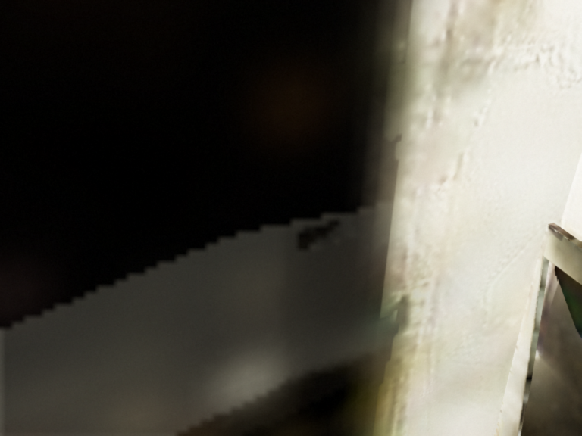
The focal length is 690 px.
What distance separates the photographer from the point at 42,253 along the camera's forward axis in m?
0.603

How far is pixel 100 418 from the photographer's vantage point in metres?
0.747

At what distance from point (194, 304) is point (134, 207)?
143mm

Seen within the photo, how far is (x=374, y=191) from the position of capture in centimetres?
72.0

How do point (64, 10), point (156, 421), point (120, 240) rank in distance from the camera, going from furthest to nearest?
1. point (156, 421)
2. point (120, 240)
3. point (64, 10)

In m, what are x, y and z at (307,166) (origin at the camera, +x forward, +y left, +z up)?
(0.666, -0.016, 0.050)

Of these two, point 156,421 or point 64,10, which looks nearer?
point 64,10

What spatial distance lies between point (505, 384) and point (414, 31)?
2.128 ft

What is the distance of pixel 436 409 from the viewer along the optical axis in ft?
3.342

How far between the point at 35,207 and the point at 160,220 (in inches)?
4.33

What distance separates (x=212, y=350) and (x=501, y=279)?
0.394 metres

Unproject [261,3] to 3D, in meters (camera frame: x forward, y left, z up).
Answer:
(0.554, 0.024, 0.173)

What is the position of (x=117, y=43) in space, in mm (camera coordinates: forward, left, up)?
(526, 133, 134)

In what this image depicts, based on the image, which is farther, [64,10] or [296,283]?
[296,283]

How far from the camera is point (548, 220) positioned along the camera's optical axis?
868 mm

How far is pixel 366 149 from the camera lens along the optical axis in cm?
68.3

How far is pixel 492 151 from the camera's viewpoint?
757 millimetres

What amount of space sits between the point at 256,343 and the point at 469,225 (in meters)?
0.285

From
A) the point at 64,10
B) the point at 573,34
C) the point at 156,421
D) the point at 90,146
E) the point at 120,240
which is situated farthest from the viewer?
the point at 156,421

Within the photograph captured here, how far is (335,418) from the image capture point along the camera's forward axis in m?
0.927

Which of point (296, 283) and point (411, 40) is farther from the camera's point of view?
point (296, 283)

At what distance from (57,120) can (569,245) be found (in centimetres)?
61.7

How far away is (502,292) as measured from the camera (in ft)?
3.008
